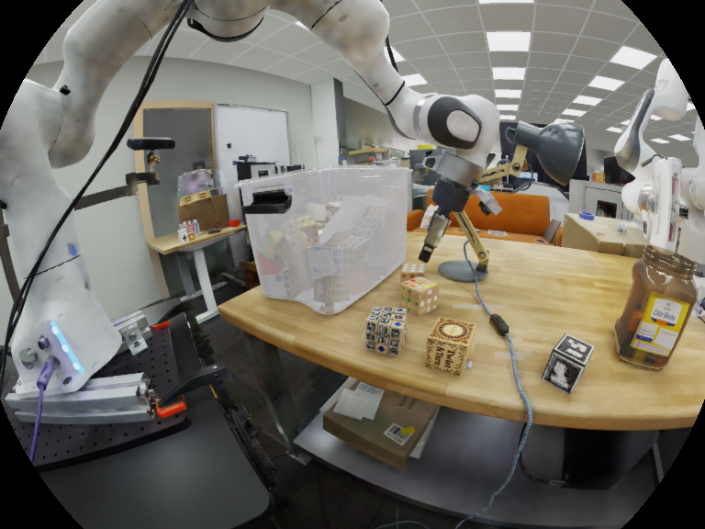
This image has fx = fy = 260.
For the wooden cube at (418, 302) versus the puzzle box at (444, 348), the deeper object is the wooden cube.
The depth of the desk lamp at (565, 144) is 36.2 centimeters.
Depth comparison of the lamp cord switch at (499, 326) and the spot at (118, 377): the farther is the lamp cord switch at (499, 326).
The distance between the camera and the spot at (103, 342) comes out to 22.3 centimeters.
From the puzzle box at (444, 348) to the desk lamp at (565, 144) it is 47.3 centimeters.
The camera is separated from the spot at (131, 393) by 18.6 centimeters.
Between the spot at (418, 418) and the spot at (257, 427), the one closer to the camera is the spot at (418, 418).
